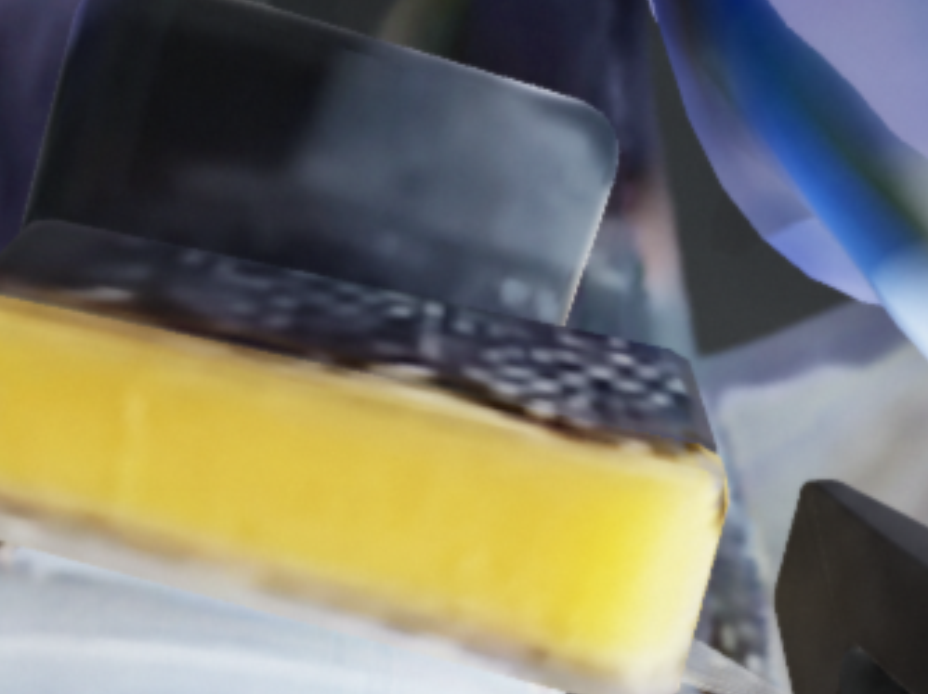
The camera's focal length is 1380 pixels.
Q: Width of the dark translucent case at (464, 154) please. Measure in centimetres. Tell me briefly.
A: Measured across, the dark translucent case at (464, 154) comes to 2.5 cm.
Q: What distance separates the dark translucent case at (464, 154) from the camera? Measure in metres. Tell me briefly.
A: From the lens, the dark translucent case at (464, 154) is about 0.142 m away.
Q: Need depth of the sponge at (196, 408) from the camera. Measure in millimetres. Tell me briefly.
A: The distance from the camera to the sponge at (196, 408) is 121 mm.
